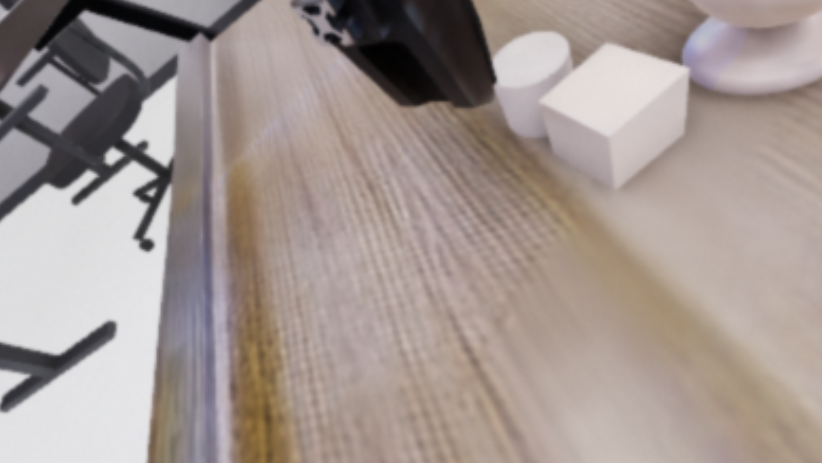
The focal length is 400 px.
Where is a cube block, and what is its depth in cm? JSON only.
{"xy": [620, 91], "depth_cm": 12.1}
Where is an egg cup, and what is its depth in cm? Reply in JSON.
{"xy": [759, 3], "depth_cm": 10.3}
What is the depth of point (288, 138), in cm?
26.3
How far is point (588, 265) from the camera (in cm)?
12.8
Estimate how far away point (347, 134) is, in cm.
23.2
